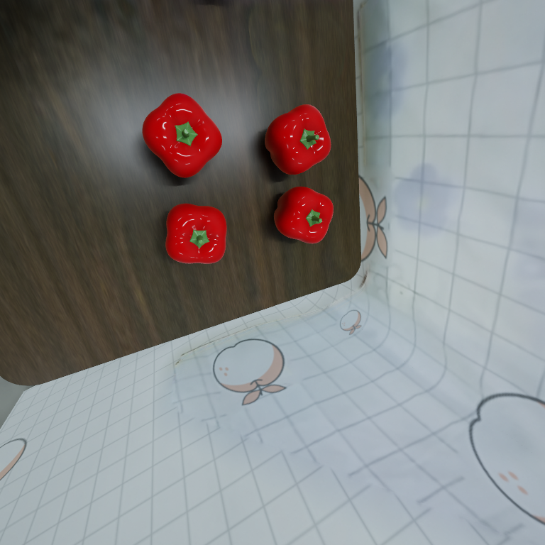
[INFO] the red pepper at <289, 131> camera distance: 33 cm.
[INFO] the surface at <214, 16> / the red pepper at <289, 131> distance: 18 cm.
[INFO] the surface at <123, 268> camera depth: 39 cm.
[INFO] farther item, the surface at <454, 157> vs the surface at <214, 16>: The surface at <454, 157>.
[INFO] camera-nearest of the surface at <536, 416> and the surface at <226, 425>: The surface at <536, 416>.
